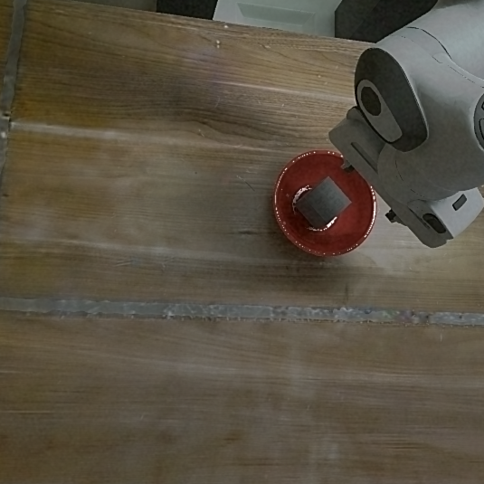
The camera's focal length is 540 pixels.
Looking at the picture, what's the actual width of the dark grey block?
0.070 m.

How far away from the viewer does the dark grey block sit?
0.806 m.

